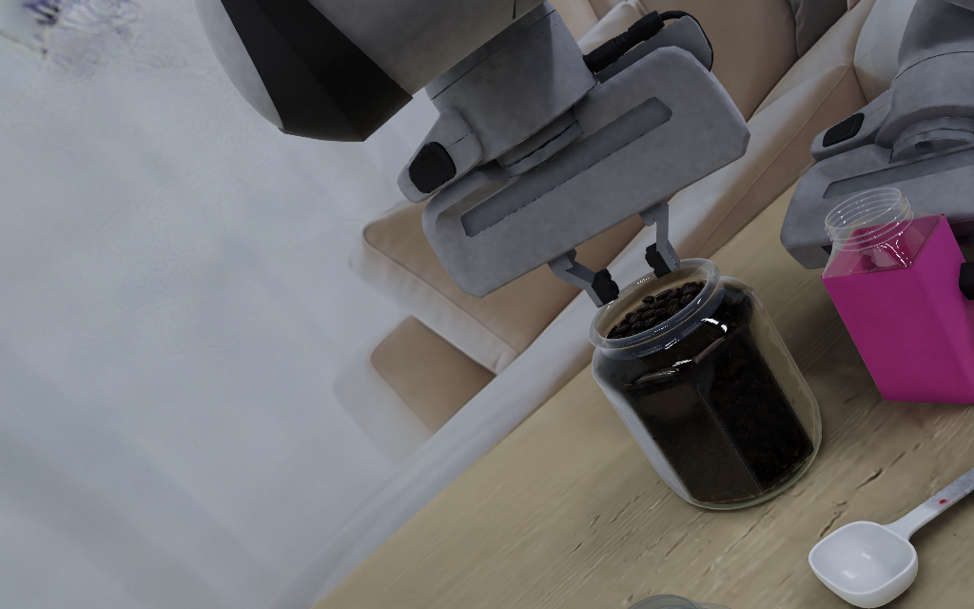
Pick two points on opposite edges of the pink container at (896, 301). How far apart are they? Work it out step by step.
Physical size ≈ 13.8 cm
Opposite edges: (896, 188), (896, 401)
Size in pixels = 401 − 188 = 213 px
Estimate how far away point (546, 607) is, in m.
0.47
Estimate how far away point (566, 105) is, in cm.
36.2
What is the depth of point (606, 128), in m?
0.38
